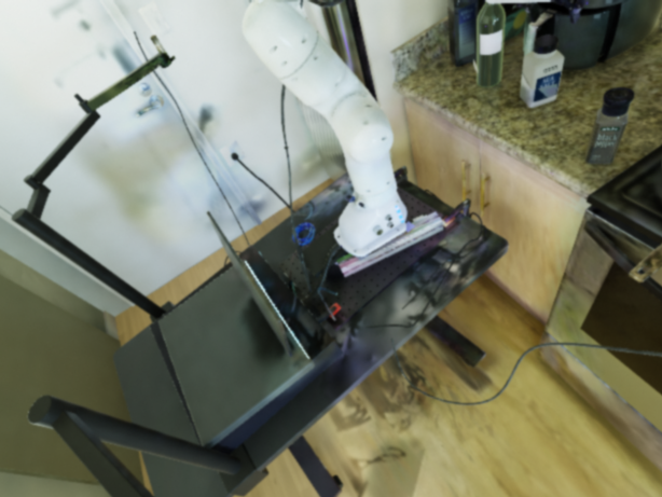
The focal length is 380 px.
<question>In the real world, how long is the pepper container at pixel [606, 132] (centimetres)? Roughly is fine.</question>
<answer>17</answer>
